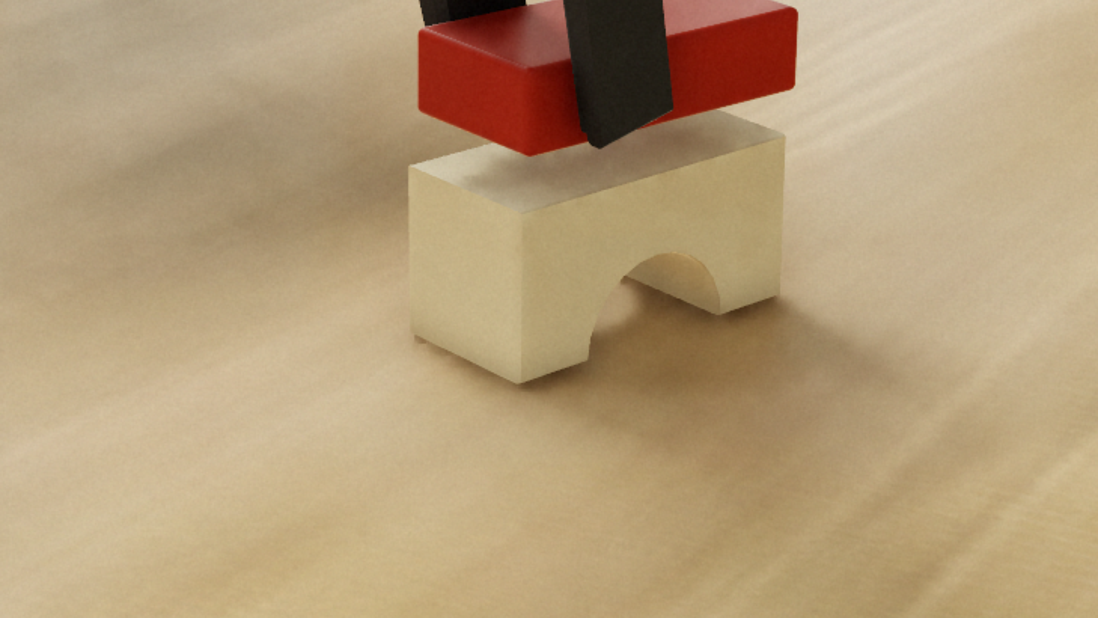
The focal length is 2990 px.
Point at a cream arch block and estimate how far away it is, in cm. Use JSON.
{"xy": [517, 281], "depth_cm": 48.3}
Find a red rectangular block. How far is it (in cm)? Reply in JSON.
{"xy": [505, 101], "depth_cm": 47.9}
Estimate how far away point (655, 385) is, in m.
0.491
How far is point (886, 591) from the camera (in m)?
0.426
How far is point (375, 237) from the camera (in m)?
0.550
